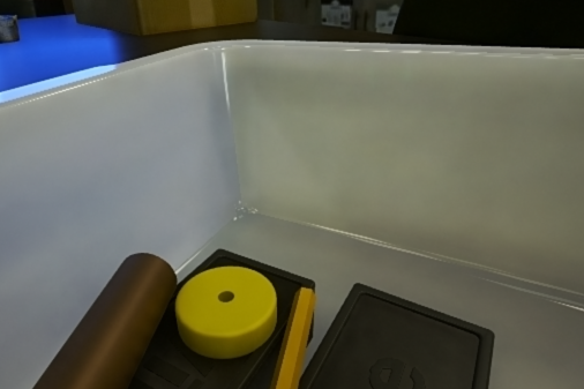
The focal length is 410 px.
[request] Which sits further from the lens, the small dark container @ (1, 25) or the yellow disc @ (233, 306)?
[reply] It would be the small dark container.
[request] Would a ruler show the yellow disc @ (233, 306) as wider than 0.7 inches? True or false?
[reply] True
